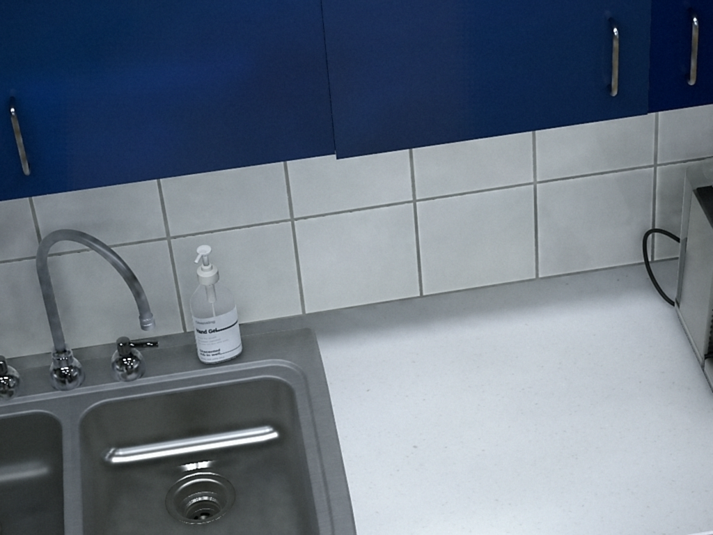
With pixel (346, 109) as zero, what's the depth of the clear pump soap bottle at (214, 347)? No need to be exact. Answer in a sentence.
It's 2 feet farther away.
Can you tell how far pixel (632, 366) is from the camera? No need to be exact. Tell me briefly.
Roughly 9 feet.
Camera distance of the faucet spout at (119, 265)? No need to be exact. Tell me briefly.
9 feet or so.
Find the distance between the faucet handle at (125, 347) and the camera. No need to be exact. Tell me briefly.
Roughly 10 feet from the viewpoint.
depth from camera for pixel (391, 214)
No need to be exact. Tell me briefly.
10 feet from the camera.
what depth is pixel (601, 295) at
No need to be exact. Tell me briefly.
Close to 10 feet.
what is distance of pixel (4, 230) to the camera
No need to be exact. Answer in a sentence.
Its depth is about 9 feet.
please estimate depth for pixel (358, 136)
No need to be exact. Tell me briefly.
8 feet.
